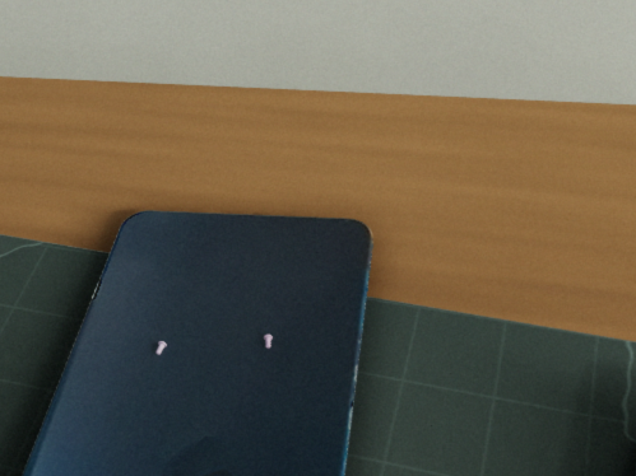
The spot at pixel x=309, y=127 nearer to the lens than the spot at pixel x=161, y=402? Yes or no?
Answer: No.
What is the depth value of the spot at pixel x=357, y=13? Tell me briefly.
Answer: Looks like 34.8 centimeters.
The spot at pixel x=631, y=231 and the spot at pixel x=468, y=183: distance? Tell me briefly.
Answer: It's about 5.0 centimeters.
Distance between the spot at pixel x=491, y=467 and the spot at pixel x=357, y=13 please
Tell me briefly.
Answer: The distance is about 21.8 centimeters.
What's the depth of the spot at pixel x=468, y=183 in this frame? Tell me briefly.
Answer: Roughly 25.4 centimeters.
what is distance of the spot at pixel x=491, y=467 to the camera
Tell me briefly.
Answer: The spot at pixel x=491, y=467 sits about 19.4 centimeters away.
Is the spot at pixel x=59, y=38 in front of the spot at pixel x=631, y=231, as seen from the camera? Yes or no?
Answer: No.
